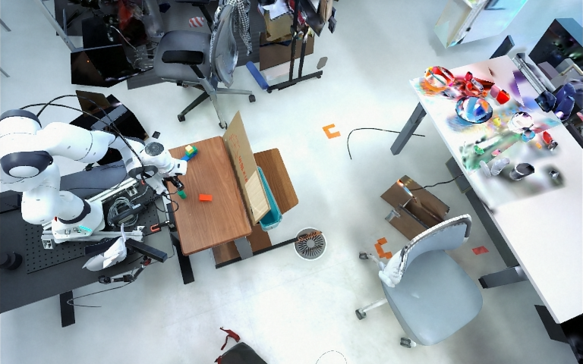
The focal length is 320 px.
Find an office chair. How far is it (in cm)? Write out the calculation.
Pixel: (420, 271)
Edge pixels: (355, 312), (466, 273)
Span in pixels = sqrt((466 - 355)^2 + (312 - 273)^2) = 118 px
Real span ≈ 72.9 cm
Distance from the camera = focal length * real span / span in pixels = 320 * 72.9 / 118 = 197.7 cm
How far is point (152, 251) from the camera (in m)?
1.226
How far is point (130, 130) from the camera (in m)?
2.447
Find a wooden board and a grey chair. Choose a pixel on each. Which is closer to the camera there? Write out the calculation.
Wooden board: pixel (256, 194), depth ≈ 163.3 cm
Grey chair: pixel (182, 54), depth ≈ 205.5 cm
Depths: 163.3 < 205.5
Answer: wooden board
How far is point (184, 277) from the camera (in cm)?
219.8
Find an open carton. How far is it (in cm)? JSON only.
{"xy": [417, 214], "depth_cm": 235.4}
